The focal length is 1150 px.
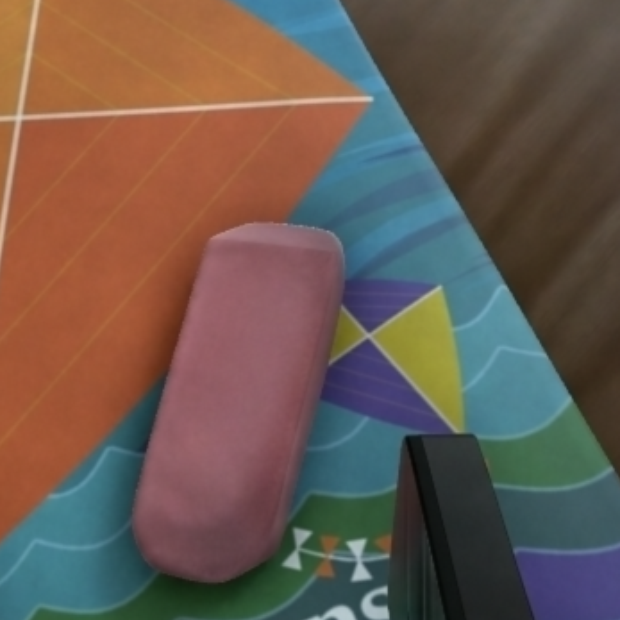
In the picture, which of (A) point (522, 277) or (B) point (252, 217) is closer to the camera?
(B) point (252, 217)

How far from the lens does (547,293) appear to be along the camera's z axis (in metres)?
0.21

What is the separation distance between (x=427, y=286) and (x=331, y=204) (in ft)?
0.07

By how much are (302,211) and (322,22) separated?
3.8 cm

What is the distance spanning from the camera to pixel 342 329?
0.17 m

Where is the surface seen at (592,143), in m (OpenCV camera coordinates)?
(0.053, -0.031, 0.224)

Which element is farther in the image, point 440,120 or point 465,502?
point 440,120

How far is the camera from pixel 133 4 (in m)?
0.21

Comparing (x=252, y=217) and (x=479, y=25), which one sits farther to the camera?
(x=479, y=25)

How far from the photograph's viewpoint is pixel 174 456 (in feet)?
0.51

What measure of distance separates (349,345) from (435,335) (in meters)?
0.01

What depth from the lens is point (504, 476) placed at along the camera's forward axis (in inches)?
6.23

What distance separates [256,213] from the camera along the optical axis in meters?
0.18

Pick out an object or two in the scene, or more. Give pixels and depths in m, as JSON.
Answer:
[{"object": "pink block", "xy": [211, 477], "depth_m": 0.154}]

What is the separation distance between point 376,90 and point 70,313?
0.202 ft

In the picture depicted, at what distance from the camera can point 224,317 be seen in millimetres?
165

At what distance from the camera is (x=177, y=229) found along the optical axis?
184mm

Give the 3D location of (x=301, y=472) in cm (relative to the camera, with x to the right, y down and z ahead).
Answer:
(-0.1, 2.3, 16.2)
